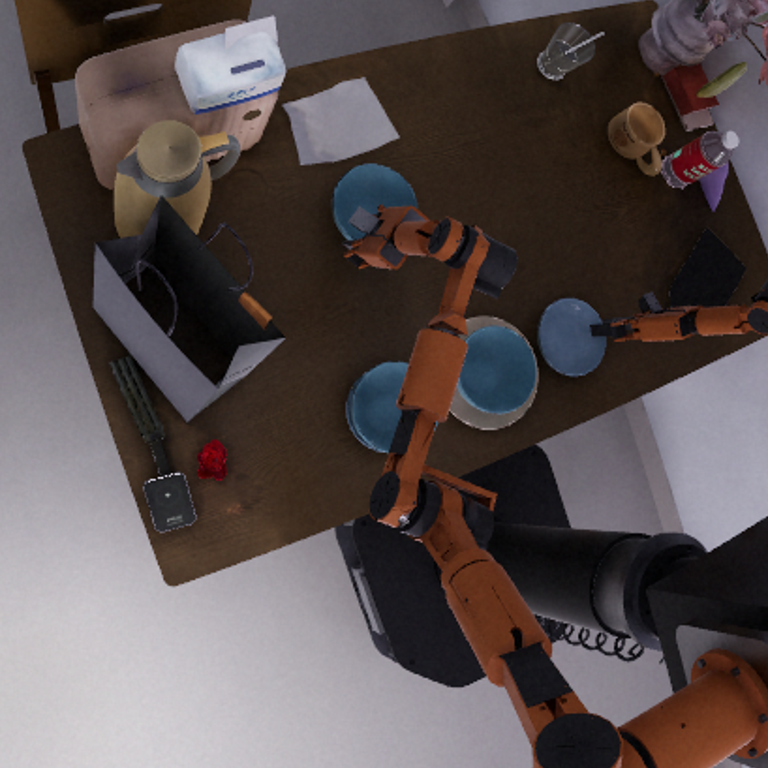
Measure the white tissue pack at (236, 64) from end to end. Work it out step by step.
Real span ≈ 13.9 cm
Endpoints: (180, 81), (279, 53)
Apparent span = √((279 - 180)² + (81 - 53)²) = 103 px
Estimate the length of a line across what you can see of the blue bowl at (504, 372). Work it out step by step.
Real span ≈ 14.1 cm
Endpoints: (491, 412), (505, 327)
Apparent span = √((505 - 491)² + (412 - 327)²) = 86 px
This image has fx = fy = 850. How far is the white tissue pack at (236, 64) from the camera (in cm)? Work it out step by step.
Distance = focal length × real span / apparent span = 850 × 13.9 / 103 = 114.7 cm
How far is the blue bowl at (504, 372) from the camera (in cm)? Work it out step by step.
Distance = focal length × real span / apparent span = 850 × 14.1 / 86 = 139.4 cm
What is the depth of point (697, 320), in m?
1.207
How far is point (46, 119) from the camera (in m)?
1.544
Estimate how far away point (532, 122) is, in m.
1.494
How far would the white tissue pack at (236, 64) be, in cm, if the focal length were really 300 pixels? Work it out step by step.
Distance = focal length × real span / apparent span = 300 × 13.9 / 103 = 40.5 cm
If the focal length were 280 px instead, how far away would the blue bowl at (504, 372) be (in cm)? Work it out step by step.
Distance = focal length × real span / apparent span = 280 × 14.1 / 86 = 45.9 cm
